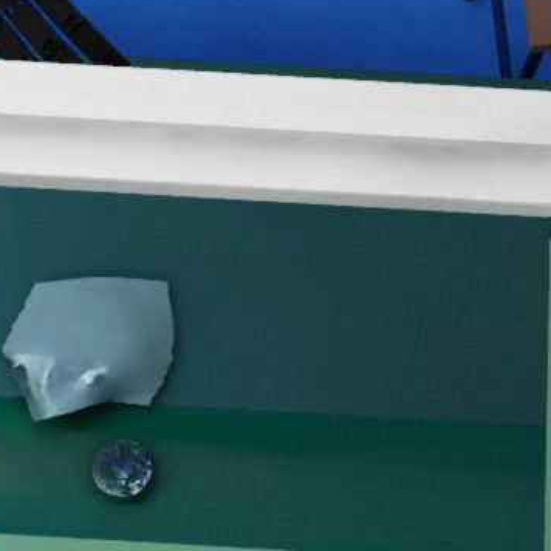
What's the actual width of the pale irregular sheet? (Unit: metres) Reply in plain English.
The span of the pale irregular sheet from edge to edge is 0.20 meters.
Camera-to-pale irregular sheet range? (Unit: metres) Reply in plain English.
The pale irregular sheet is at a depth of 4.82 meters.
